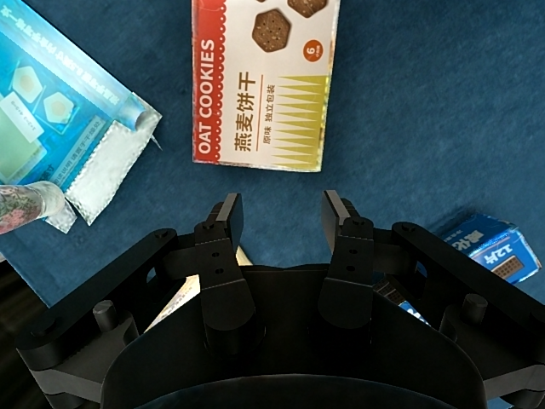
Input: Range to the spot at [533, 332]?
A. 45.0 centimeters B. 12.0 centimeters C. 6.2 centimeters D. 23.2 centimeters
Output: C
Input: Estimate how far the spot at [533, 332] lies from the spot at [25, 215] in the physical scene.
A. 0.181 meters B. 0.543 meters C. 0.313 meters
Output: C
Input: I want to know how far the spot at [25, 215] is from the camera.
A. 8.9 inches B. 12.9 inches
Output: A
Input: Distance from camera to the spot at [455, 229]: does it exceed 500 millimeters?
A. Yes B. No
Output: B
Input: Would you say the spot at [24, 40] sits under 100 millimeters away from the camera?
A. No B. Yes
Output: A
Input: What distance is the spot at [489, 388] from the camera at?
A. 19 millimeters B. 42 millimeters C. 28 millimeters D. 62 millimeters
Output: D
